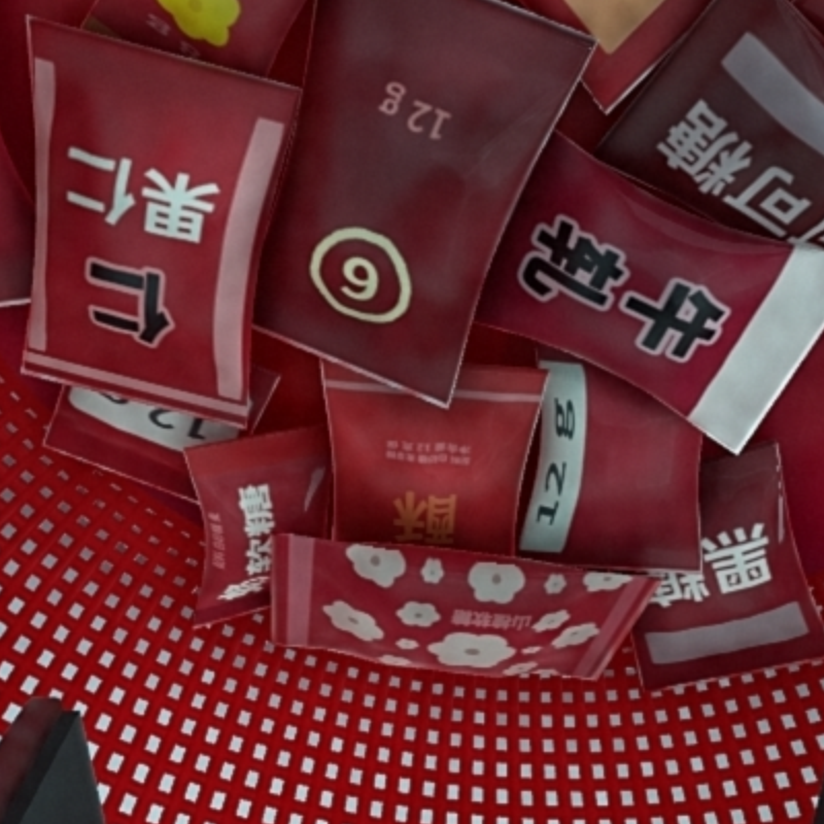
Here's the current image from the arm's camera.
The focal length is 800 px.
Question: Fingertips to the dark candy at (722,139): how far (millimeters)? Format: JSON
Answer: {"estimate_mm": 96}

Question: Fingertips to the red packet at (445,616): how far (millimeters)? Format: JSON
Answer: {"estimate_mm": 50}

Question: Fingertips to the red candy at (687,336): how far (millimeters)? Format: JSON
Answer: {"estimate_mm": 73}

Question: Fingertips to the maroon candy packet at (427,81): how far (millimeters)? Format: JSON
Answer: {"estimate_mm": 95}

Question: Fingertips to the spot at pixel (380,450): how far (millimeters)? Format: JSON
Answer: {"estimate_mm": 62}

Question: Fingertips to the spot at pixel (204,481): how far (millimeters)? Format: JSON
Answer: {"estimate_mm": 73}

